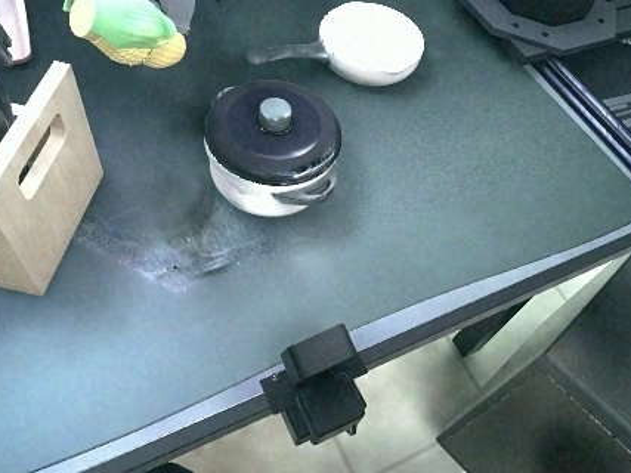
> Of the white pan at column 356, row 30 and the toy corn at column 141, row 33, is the latter farther from the camera?
[A] No [B] Yes
A
> Answer this for the image: the spot at column 189, row 442 closer to the camera than the cookware at column 265, row 139?
[A] No [B] Yes
B
> What is the distance between the camera and the white pot at column 271, row 198?
[A] 14 centimeters [B] 26 centimeters [C] 88 centimeters [D] 48 centimeters
D
